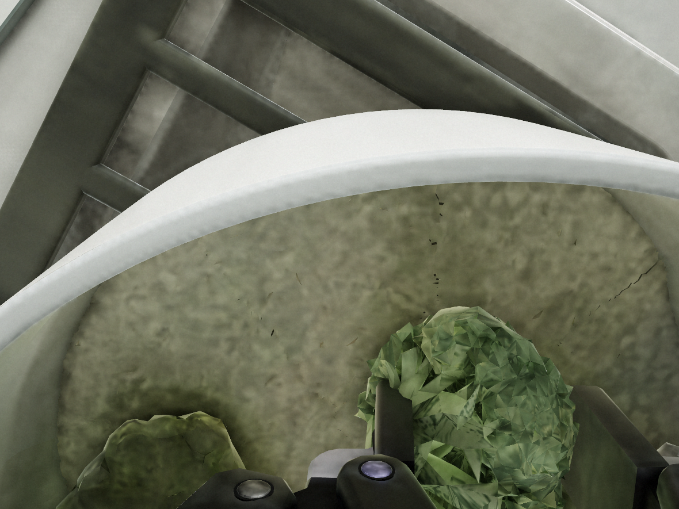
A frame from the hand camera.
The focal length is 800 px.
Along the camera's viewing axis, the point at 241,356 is 7.6 in out.
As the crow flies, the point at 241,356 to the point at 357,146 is 4.0 in.
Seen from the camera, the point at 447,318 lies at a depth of 5.8 in.
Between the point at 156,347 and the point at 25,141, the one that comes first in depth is the point at 156,347.
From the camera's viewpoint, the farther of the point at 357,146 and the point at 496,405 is the point at 496,405.
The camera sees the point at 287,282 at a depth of 7.3 in.
